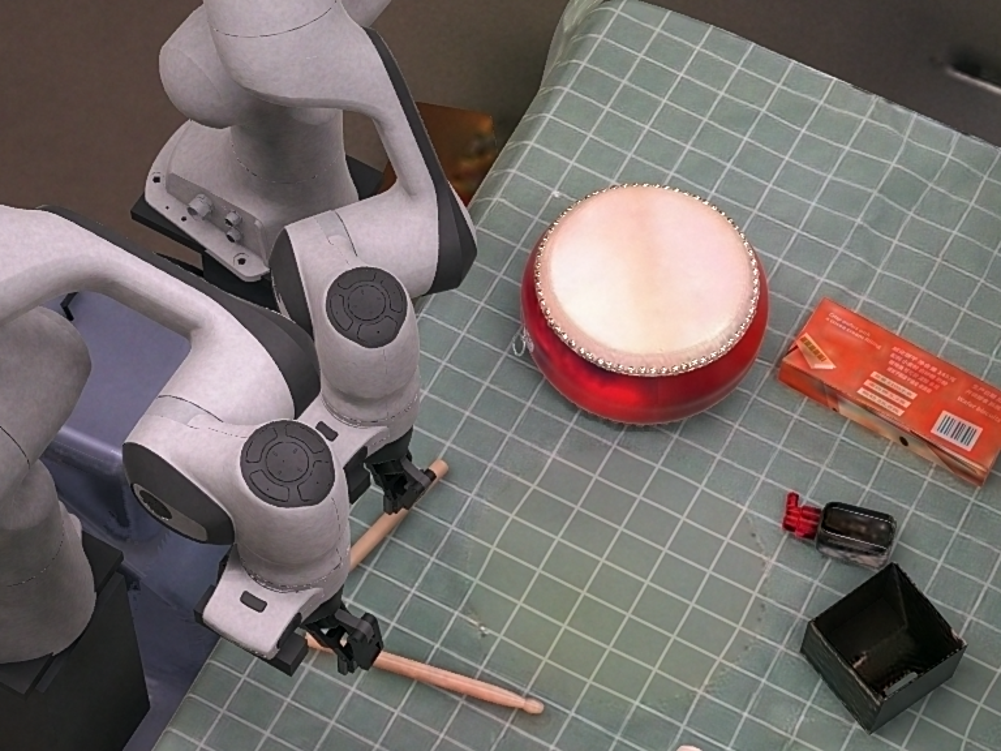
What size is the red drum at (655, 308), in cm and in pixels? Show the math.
True size ≈ 24.2 cm
Opposite edges: (524, 270), (762, 339)
Apparent size = √((762 − 524)² + (339 − 270)²) = 248 px
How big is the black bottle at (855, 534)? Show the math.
True size ≈ 7.3 cm
Opposite edges: (818, 525), (892, 543)
Apparent size = √((892 − 818)² + (543 − 525)²) = 76 px
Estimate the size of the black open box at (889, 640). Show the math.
True size ≈ 12.6 cm
Opposite edges: (831, 689), (933, 605)
Apparent size = √((933 − 831)² + (689 − 605)²) = 132 px
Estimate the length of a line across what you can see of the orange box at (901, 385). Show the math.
True size ≈ 9.5 cm
Opposite edges: (877, 432), (921, 348)
Apparent size = √((921 − 877)² + (432 − 348)²) = 95 px
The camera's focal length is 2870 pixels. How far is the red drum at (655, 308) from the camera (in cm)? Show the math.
Depth = focal length × true size / apparent size = 2870 × 24.2 / 248 = 280.1 cm
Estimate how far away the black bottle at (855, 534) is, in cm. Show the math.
Depth = focal length × true size / apparent size = 2870 × 7.3 / 76 = 275.7 cm
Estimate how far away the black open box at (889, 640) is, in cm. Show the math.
Depth = focal length × true size / apparent size = 2870 × 12.6 / 132 = 274.0 cm
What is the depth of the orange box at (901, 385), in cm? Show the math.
Depth = focal length × true size / apparent size = 2870 × 9.5 / 95 = 287.0 cm
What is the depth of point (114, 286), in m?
2.203
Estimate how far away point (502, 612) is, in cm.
275.8
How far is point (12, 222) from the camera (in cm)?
215.3
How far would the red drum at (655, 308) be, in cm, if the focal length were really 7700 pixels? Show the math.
Depth = focal length × true size / apparent size = 7700 × 24.2 / 248 = 751.4 cm
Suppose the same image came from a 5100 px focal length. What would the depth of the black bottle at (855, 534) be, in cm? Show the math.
Depth = focal length × true size / apparent size = 5100 × 7.3 / 76 = 489.9 cm
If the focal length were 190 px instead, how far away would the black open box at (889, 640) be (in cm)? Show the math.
Depth = focal length × true size / apparent size = 190 × 12.6 / 132 = 18.1 cm
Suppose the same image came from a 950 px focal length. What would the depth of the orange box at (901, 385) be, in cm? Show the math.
Depth = focal length × true size / apparent size = 950 × 9.5 / 95 = 95.0 cm
